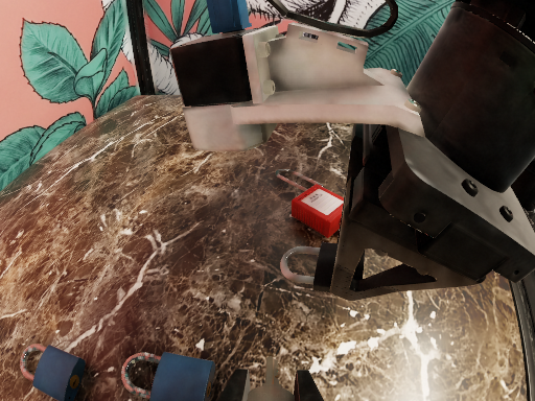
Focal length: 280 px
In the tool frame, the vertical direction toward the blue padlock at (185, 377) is down.
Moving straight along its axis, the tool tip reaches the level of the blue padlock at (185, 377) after 38 millimeters.
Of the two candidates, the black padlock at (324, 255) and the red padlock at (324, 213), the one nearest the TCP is the black padlock.
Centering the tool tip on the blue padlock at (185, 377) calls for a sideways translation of 53 millimeters to the left.
